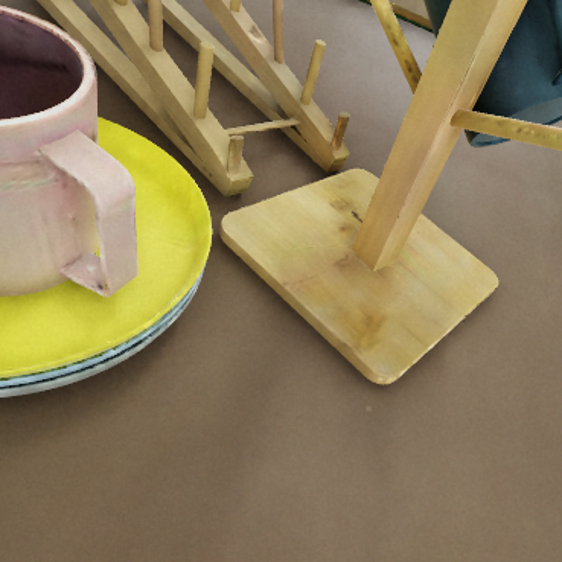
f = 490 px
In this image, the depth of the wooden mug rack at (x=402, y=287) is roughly 0.336 m.
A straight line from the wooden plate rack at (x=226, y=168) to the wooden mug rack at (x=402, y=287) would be 0.149 m long.
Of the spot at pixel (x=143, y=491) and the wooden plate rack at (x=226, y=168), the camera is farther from the wooden plate rack at (x=226, y=168).
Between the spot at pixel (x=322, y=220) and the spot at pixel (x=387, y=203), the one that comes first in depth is the spot at pixel (x=387, y=203).
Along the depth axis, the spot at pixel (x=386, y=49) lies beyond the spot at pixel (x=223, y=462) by 0.417 m.
